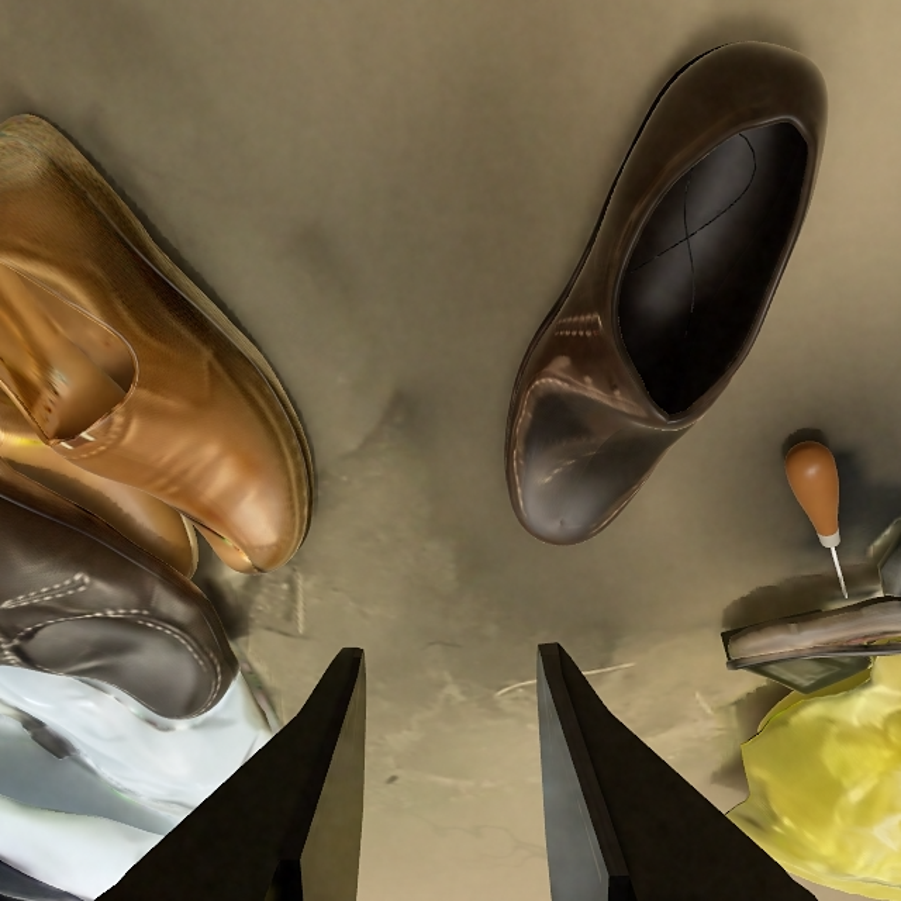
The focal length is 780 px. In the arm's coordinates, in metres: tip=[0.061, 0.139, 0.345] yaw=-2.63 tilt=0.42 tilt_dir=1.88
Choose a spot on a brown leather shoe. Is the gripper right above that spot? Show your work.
Brown leather shoe: pixel (577, 376)
Where the gripper would land: (500, 231)
Gap right in the image ≈ 0.039 m
Gap up in the image ≈ -0.047 m
Image right, in the arm's axes = (cos(yaw), sin(yaw)) = (cos(-2.63), sin(-2.63)) = (-0.872, -0.490)
Image up, in the arm's axes = (-sin(yaw), cos(yaw)) = (0.490, -0.872)
Move = gap right * image right + gap up * image up = 0.039 * (-0.872, -0.490) + (-0.047) * (0.490, -0.872) = (-0.057, 0.022) m
New position = tip + move = (0.061, 0.139) + (-0.057, 0.022) = (0.004, 0.161) m
Length of the move = sqrt((-0.057)^2 + 0.022^2) = 0.061 m
Lined up (within 0.02 m)? 0.061 >= 0.02, so no
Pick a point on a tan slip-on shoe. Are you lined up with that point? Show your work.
Tan slip-on shoe: pixel (176, 363)
Where the gripper would land: (500, 231)
Gap right in the image ≈ -0.157 m
Gap up in the image ≈ -0.053 m
Image right, in the arm's axes = (cos(yaw), sin(yaw)) = (cos(-2.63), sin(-2.63)) = (-0.872, -0.490)
Image up, in the arm's axes = (-sin(yaw), cos(yaw)) = (0.490, -0.872)
Move = gap right * image right + gap up * image up = -0.157 * (-0.872, -0.490) + (-0.053) * (0.490, -0.872) = (0.111, 0.123) m
New position = tip + move = (0.061, 0.139) + (0.111, 0.123) = (0.172, 0.262) m
Length of the move = sqrt(0.111^2 + 0.123^2) = 0.166 m
Lined up (within 0.02 m)? 0.166 >= 0.02, so no
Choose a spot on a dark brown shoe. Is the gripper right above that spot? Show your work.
Dark brown shoe: pixel (51, 551)
Where the gripper would land: (500, 231)
Gap right in the image ≈ -0.238 m
Gap up in the image ≈ -0.156 m
Image right, in the arm's axes = (cos(yaw), sin(yaw)) = (cos(-2.63), sin(-2.63)) = (-0.872, -0.490)
Image up, in the arm's axes = (-sin(yaw), cos(yaw)) = (0.490, -0.872)
Move = gap right * image right + gap up * image up = -0.238 * (-0.872, -0.490) + (-0.156) * (0.490, -0.872) = (0.131, 0.253) m
New position = tip + move = (0.061, 0.139) + (0.131, 0.253) = (0.192, 0.392) m
Length of the move = sqrt(0.131^2 + 0.253^2) = 0.285 m
Lined up (within 0.02 m)? 0.285 >= 0.02, so no
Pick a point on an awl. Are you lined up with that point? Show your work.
Awl: pixel (817, 490)
Where the gripper would land: (500, 231)
Gap right in the image ≈ 0.180 m
Gap up in the image ≈ -0.132 m
Image right, in the arm's axes = (cos(yaw), sin(yaw)) = (cos(-2.63), sin(-2.63)) = (-0.872, -0.490)
Image up, in the arm's axes = (-sin(yaw), cos(yaw)) = (0.490, -0.872)
Move = gap right * image right + gap up * image up = 0.180 * (-0.872, -0.490) + (-0.132) * (0.490, -0.872) = (-0.222, 0.027) m
New position = tip + move = (0.061, 0.139) + (-0.222, 0.027) = (-0.161, 0.166) m
Length of the move = sqrt((-0.222)^2 + 0.027^2) = 0.224 m
Lined up (within 0.02 m)? 0.224 >= 0.02, so no
